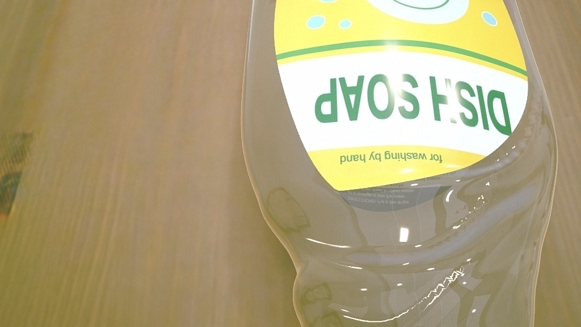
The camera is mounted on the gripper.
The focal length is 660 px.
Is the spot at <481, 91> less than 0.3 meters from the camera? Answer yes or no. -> yes
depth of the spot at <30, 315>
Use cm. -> That's 20.3 centimeters.
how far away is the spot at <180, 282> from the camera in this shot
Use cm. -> It's about 21.1 centimeters away.
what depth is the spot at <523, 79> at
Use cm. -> It's about 21.1 centimeters away.
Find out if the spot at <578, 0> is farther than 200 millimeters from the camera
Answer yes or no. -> yes
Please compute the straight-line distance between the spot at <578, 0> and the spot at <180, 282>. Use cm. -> Looks like 21.7 centimeters.
